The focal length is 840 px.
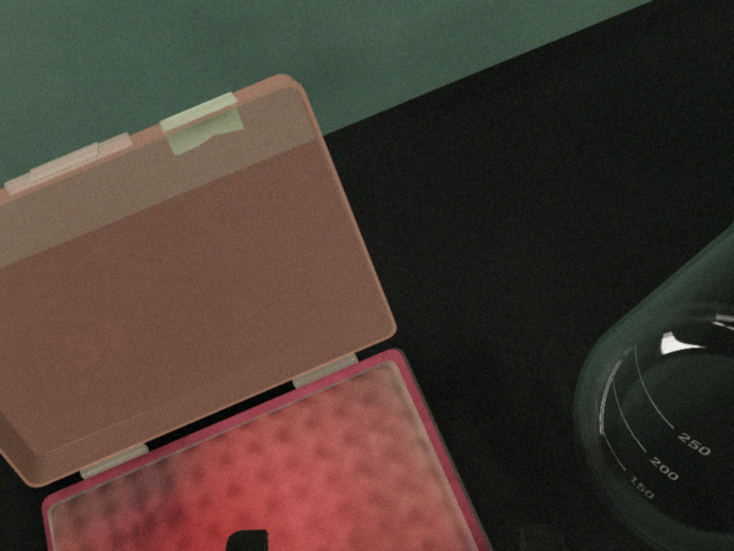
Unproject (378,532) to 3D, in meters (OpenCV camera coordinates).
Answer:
(0.003, 0.065, 0.211)

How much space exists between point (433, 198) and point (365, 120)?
0.049 meters

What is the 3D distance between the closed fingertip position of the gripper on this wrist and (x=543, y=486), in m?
0.092

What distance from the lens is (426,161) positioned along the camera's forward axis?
0.325 metres

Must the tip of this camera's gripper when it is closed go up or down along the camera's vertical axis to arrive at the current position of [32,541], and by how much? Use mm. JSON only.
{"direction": "down", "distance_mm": 25}

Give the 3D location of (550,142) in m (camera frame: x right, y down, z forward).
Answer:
(0.070, -0.051, 0.319)

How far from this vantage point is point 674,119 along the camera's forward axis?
31.5 centimetres

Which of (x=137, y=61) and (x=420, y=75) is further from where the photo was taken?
(x=420, y=75)

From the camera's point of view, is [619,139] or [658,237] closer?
[658,237]

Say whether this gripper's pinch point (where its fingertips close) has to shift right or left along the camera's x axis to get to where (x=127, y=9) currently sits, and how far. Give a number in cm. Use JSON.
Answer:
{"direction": "left", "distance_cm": 17.2}

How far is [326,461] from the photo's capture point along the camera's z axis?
0.729ft

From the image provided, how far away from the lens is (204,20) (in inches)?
24.13

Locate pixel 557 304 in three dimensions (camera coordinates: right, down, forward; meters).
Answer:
(0.065, 0.010, 0.286)

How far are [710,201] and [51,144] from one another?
520mm

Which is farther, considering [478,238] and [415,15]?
[415,15]

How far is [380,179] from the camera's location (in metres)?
0.325

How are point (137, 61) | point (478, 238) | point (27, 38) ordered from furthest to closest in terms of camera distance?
point (137, 61) > point (27, 38) > point (478, 238)

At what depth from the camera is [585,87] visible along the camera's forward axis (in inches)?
12.96

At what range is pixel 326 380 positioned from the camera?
0.785 feet

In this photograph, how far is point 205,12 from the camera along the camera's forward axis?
1.994 feet

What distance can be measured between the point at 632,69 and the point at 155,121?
0.445 m

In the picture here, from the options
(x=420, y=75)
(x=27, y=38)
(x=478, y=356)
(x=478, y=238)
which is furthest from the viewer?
(x=420, y=75)

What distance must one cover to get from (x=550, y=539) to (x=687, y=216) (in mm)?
161

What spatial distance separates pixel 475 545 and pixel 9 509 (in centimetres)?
16.7

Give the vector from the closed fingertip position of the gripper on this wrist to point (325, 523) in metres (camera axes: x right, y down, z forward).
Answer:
(-0.016, 0.000, 0.035)

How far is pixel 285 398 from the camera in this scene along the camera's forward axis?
0.239 meters

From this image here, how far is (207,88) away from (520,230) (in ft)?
1.407
